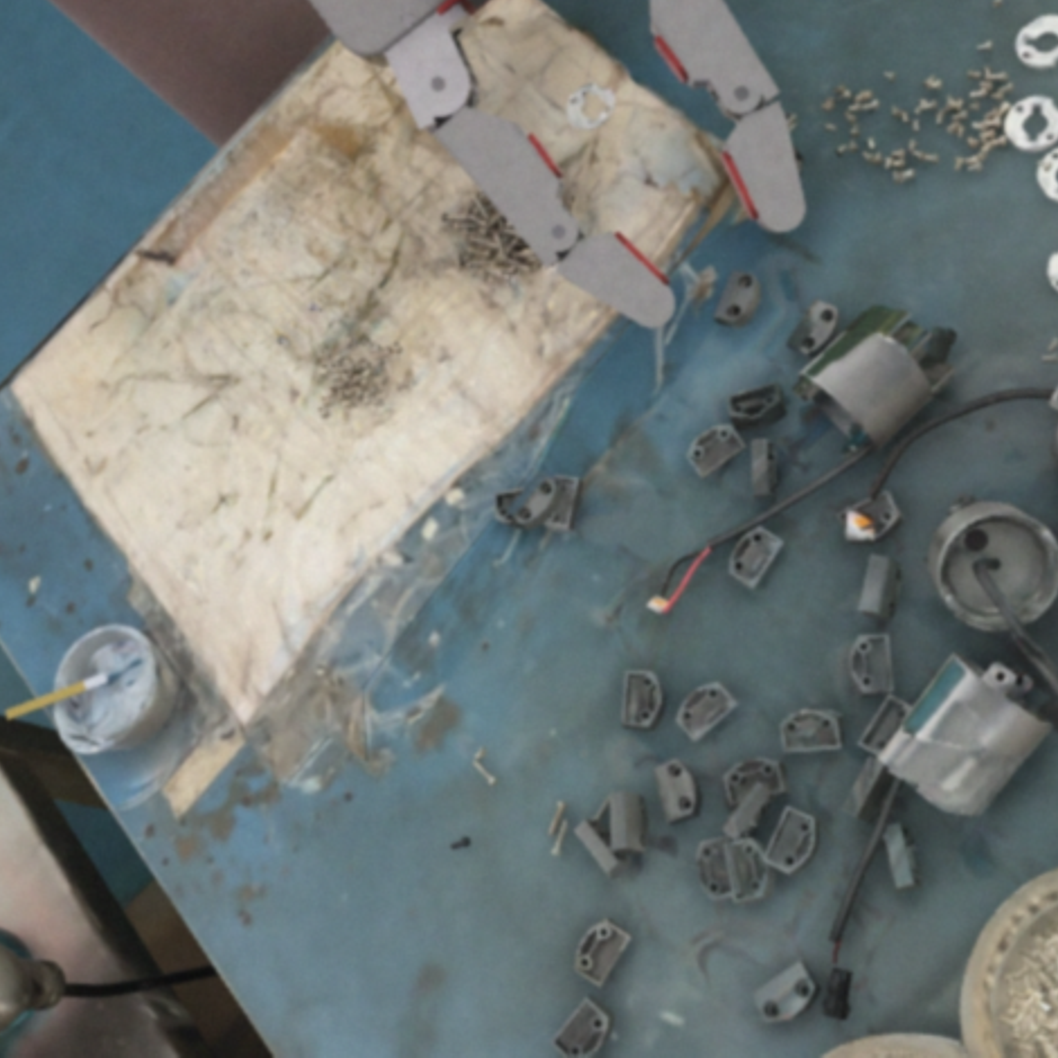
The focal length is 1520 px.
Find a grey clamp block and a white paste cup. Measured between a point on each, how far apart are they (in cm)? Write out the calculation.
Grey clamp block: at (734, 296), depth ≈ 66.5 cm
White paste cup: at (149, 683), depth ≈ 71.3 cm
Offset across the image ≈ 32.3 cm
Depth offset = 71.3 - 66.5 = 4.8 cm
Total distance = √(offset across the image² + depth offset²) = √(32.3² + 4.8²) = 32.7 cm
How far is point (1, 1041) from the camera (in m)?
1.115
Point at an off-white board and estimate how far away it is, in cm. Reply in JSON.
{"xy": [185, 491], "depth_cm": 74.7}
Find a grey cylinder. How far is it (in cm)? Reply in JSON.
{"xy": [955, 743], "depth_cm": 53.9}
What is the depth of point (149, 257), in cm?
81.2
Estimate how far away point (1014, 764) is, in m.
0.547
